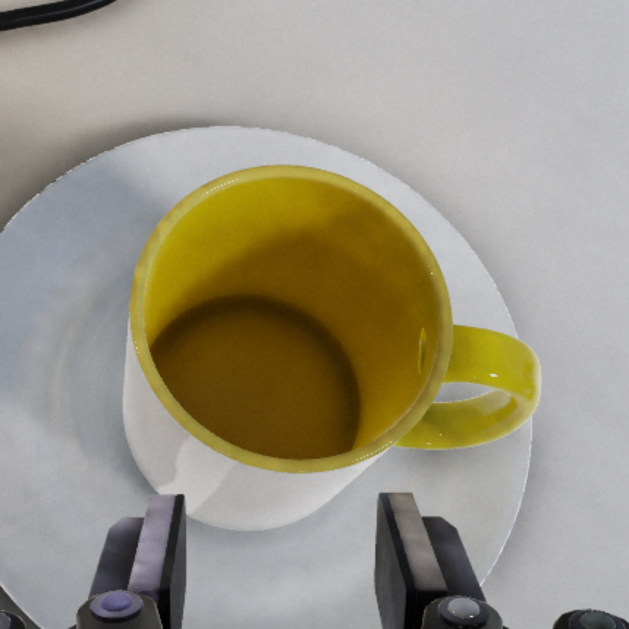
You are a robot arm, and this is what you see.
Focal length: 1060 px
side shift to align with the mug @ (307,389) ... 1.3 centimeters to the right
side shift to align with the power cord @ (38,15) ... 8.2 centimeters to the left
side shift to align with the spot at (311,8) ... 1.8 centimeters to the right
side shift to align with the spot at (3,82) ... 9.4 centimeters to the left
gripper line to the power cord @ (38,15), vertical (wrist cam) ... 9.4 centimeters up
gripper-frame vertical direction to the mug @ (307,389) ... down
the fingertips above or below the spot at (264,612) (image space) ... above
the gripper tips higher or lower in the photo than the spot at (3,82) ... lower
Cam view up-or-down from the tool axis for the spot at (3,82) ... up
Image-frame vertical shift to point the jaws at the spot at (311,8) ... up
